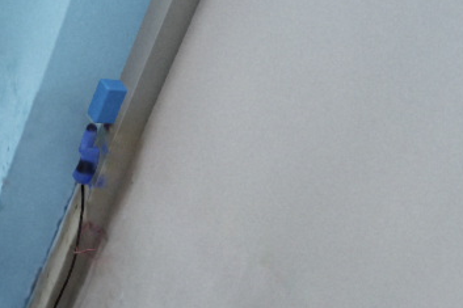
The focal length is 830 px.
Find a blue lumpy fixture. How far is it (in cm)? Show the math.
Position in the image: (81, 171)
Opposite edges: (81, 184), (96, 125)
Size in the image = √((96 - 81)² + (184 - 125)²) = 61 px
Physical size ≈ 8.5 cm
Distance = focal length · physical size / size in the image = 830 · 8.5 / 61 = 115.7 cm
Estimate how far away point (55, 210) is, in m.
1.207
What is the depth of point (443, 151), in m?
0.800
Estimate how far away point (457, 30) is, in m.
0.789
